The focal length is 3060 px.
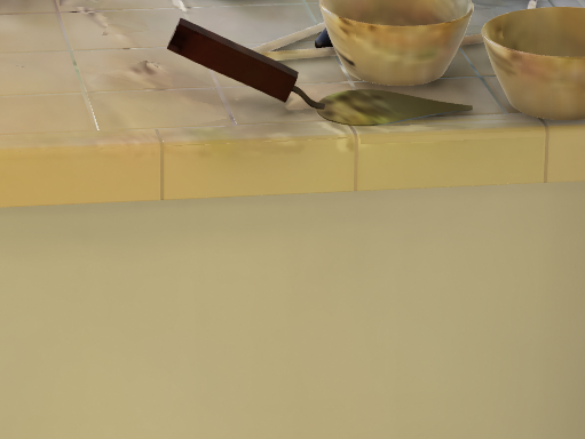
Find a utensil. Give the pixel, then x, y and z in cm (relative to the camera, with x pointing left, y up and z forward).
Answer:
[276,77], at (1.3, 11.6, 248.6)

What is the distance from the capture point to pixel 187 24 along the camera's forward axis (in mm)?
2484

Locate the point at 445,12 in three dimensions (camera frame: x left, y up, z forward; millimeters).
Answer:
(-131, 177, 2617)

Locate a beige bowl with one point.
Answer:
(560, 42)

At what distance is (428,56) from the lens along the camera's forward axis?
99.99 inches

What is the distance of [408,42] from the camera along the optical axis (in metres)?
2.525

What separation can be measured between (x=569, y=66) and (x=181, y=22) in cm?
31.6

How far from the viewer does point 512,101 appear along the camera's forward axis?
2.502 m

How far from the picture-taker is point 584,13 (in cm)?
256.8

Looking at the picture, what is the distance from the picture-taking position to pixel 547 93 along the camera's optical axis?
246.2 cm

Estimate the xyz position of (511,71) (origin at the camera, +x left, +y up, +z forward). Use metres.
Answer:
(-0.176, 0.119, 2.468)

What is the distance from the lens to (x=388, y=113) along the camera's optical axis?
8.154 feet

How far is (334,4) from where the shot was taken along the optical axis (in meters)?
2.613
